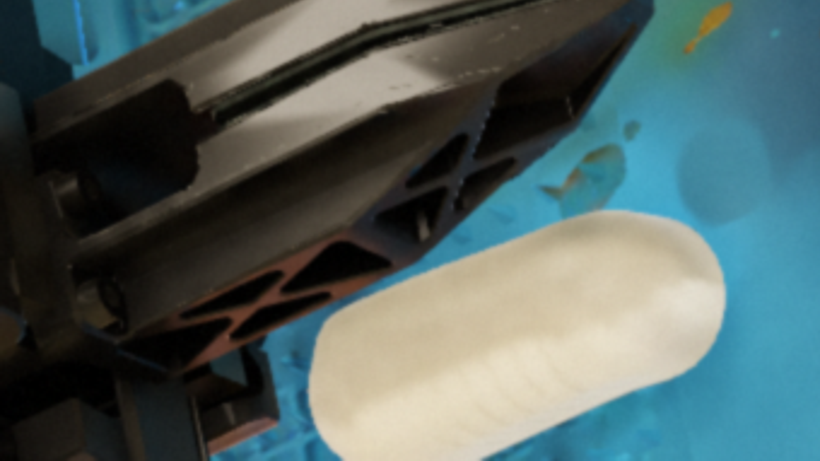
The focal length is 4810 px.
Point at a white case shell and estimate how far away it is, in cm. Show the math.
Pixel: (454, 329)
Edge pixels: (313, 421), (716, 260)
Size in pixels = √((716 - 313)² + (421 - 260)²) = 434 px
Physical size ≈ 5.9 cm
Depth = focal length · physical size / size in pixels = 4810 · 5.9 / 434 = 65.4 cm
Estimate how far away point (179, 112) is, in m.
0.562
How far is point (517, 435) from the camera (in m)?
0.649
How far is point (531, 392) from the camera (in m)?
0.634
